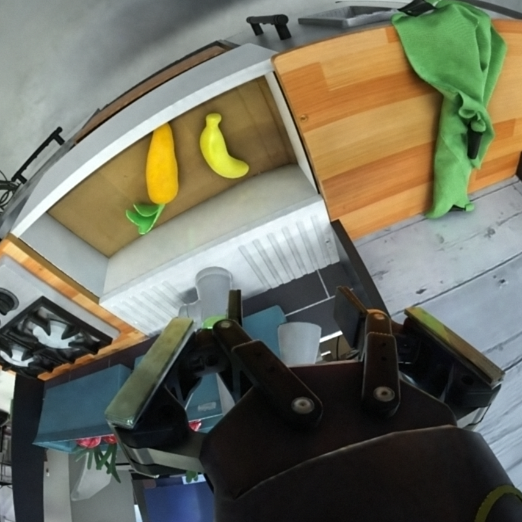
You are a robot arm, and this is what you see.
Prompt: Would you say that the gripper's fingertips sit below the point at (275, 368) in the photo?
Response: no

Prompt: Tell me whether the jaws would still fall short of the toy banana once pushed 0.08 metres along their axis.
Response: yes

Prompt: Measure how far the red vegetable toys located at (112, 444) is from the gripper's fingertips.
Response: 0.389 metres

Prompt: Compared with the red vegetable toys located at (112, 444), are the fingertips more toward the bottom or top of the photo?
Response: top

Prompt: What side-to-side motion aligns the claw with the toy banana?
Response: left by 0.047 metres

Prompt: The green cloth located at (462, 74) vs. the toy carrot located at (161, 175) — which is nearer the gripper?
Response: the toy carrot

